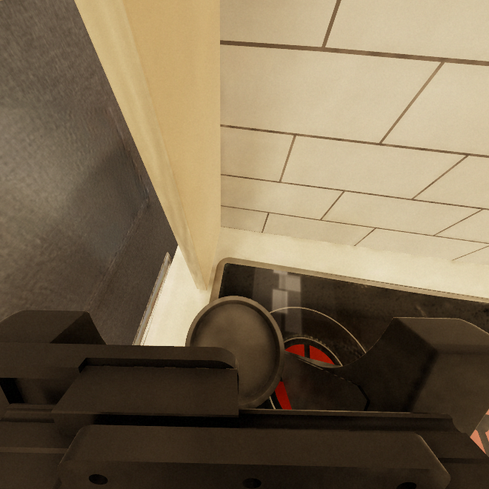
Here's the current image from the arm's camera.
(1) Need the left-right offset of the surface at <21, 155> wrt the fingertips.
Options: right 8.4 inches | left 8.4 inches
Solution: left 8.4 inches
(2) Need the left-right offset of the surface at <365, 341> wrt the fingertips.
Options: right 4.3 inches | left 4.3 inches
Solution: right 4.3 inches
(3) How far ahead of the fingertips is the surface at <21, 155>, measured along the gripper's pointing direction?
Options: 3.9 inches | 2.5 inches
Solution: 3.9 inches
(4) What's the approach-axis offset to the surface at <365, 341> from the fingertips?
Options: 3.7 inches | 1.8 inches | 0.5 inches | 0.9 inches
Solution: 0.5 inches
